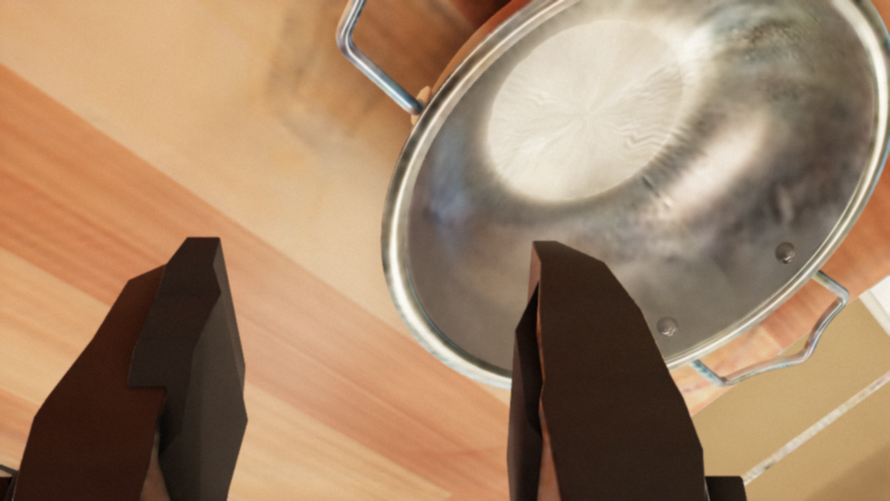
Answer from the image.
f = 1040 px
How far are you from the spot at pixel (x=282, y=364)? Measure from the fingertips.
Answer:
0.091 m.
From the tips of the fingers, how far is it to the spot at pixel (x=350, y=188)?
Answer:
0.064 m.
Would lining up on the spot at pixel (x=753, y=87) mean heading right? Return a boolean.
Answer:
True
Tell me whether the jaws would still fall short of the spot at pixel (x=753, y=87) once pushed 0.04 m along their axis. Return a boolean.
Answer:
True
